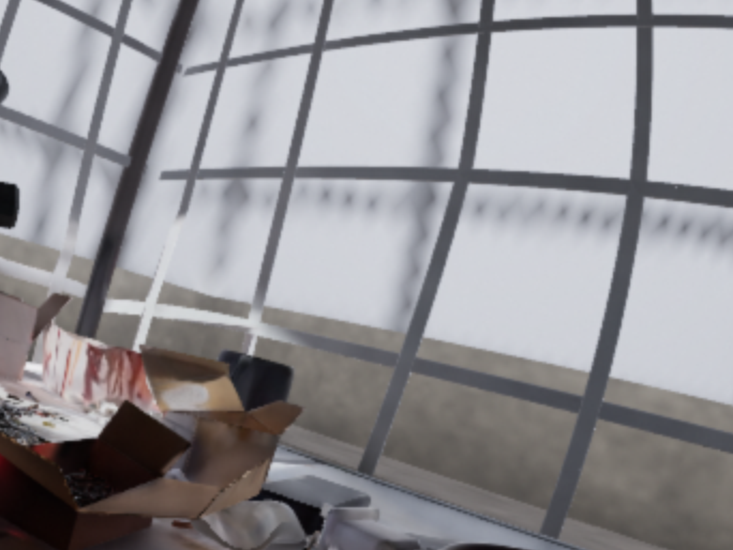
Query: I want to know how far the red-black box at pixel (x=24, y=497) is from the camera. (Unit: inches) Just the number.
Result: 10.3
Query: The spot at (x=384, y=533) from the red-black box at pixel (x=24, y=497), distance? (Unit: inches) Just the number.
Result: 7.8
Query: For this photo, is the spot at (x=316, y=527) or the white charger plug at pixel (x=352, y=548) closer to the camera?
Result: white charger plug at pixel (x=352, y=548)
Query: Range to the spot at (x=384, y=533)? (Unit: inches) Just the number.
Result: 13.8
